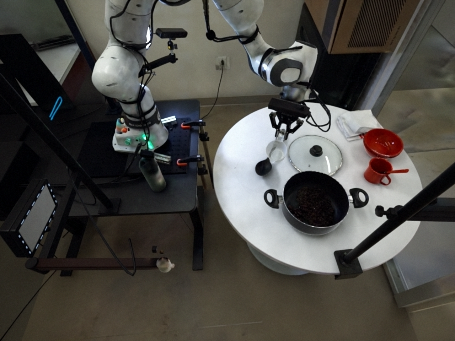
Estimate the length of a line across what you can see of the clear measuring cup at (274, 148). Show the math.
Actual size ≈ 8.1 cm
Opposite edges: (265, 150), (286, 146)
Apparent size = √((286 - 265)² + (150 - 146)²) = 21 px
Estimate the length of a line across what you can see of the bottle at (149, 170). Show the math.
Actual size ≈ 5.6 cm
Opposite edges: (142, 173), (158, 167)
Apparent size = √((158 - 142)² + (173 - 167)²) = 17 px
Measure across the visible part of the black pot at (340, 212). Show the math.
Actual size ≈ 25.4 cm
Opposite edges: (297, 173), (337, 226)
Apparent size = √((337 - 297)² + (226 - 173)²) = 66 px
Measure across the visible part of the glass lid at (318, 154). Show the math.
Actual size ≈ 24.8 cm
Opposite edges: (287, 151), (342, 158)
Apparent size = √((342 - 287)² + (158 - 151)²) = 55 px
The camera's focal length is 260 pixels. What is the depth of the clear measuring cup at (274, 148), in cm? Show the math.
Distance from the camera = focal length · actual size / apparent size = 260 · 8.1 / 21 = 100.3 cm
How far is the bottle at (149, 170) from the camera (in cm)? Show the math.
Distance from the camera = focal length · actual size / apparent size = 260 · 5.6 / 17 = 85.6 cm
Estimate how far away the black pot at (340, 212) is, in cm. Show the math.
Distance from the camera = focal length · actual size / apparent size = 260 · 25.4 / 66 = 100.1 cm
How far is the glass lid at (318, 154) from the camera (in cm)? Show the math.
Distance from the camera = focal length · actual size / apparent size = 260 · 24.8 / 55 = 117.2 cm
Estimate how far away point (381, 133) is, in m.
1.200
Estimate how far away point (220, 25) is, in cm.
191.8
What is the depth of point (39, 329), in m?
1.474
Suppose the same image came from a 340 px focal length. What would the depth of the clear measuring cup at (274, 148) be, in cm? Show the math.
Distance from the camera = focal length · actual size / apparent size = 340 · 8.1 / 21 = 131.1 cm
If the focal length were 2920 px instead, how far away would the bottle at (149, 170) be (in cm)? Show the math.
Distance from the camera = focal length · actual size / apparent size = 2920 · 5.6 / 17 = 961.9 cm
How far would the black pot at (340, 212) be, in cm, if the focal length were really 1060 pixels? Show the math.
Distance from the camera = focal length · actual size / apparent size = 1060 · 25.4 / 66 = 407.9 cm
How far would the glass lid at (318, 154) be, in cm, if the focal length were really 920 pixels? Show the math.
Distance from the camera = focal length · actual size / apparent size = 920 · 24.8 / 55 = 414.8 cm
